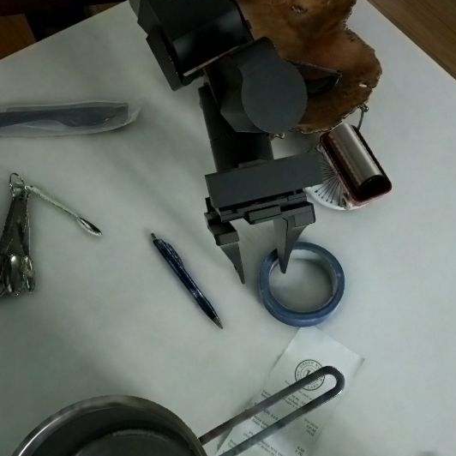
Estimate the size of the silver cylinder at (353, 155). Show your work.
Actual size ≈ 8.7 cm
Endpoints: (337, 126), (374, 190)
Apparent size = √((374 − 337)² + (190 − 126)²) = 74 px
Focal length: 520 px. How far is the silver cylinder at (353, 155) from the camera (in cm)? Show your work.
Distance from the camera = focal length × actual size ÷ apparent size = 520 × 8.7 ÷ 74 = 61.1 cm
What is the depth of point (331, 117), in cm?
63.4
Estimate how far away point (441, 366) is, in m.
0.569
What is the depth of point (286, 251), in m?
0.539
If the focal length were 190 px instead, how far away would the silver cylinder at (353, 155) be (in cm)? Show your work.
Distance from the camera = focal length × actual size ÷ apparent size = 190 × 8.7 ÷ 74 = 22.3 cm
